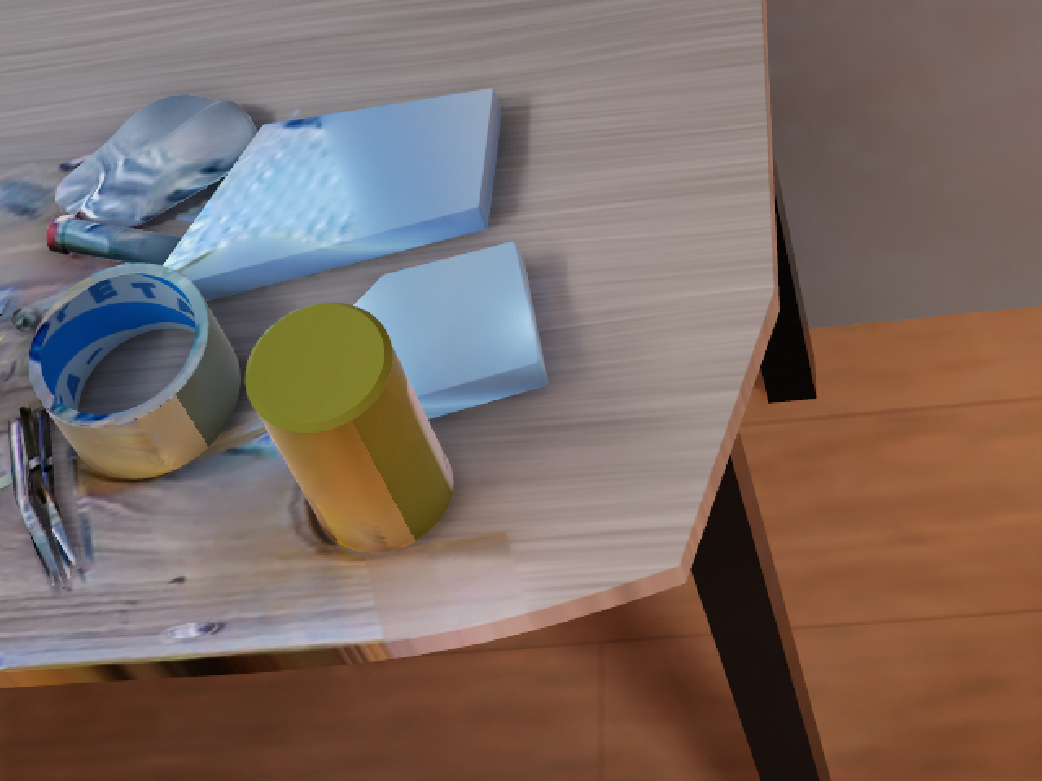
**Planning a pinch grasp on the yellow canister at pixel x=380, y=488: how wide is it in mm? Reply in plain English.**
Approximately 65 mm.

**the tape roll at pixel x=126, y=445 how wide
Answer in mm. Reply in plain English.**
Something like 90 mm.

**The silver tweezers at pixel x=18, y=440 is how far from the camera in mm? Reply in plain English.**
Its depth is about 1154 mm.

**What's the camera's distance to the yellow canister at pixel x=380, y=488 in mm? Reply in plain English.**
1040 mm or so.

